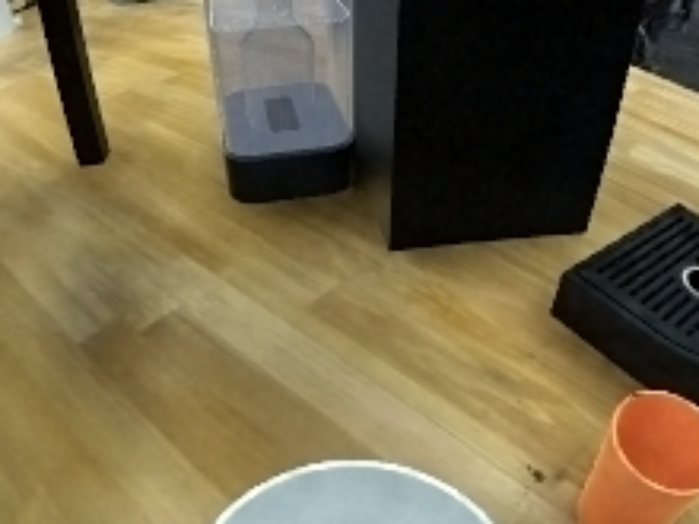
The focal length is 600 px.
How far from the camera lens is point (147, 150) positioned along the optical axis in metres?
0.434

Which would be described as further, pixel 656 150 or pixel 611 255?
pixel 656 150

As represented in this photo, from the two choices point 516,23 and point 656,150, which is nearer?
point 516,23

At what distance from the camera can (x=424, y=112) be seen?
0.901 feet

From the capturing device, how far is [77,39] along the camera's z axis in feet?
1.203

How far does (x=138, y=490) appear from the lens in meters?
0.213

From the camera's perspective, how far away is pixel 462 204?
31.2 centimetres

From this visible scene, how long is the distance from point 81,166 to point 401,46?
0.909ft

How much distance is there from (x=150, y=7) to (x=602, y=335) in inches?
31.49

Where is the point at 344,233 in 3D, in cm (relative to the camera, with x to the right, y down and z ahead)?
(-0.3, -1.6, 34.2)

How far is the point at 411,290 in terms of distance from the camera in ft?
0.992

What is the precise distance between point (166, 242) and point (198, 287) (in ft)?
0.160

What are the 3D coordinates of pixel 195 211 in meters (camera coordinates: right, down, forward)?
(-0.094, -0.033, 0.364)

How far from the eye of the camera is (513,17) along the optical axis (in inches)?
9.88

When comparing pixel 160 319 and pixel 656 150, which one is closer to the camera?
pixel 160 319

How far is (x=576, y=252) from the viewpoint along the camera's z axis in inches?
12.99

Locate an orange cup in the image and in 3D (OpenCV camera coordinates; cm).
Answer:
[665,433], at (11.3, 5.7, 18.8)

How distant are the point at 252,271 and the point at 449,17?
16.1 cm
